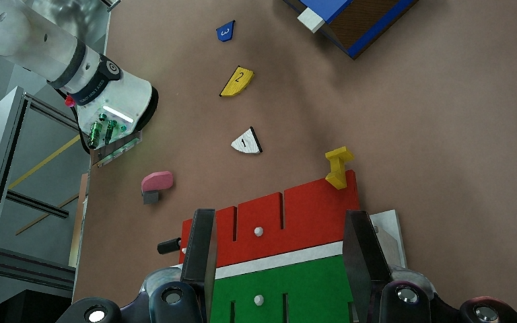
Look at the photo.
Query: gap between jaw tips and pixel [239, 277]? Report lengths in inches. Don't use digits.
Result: Sixteen inches.
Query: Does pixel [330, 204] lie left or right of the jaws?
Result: Right.
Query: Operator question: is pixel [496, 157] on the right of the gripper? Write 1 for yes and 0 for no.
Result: 1
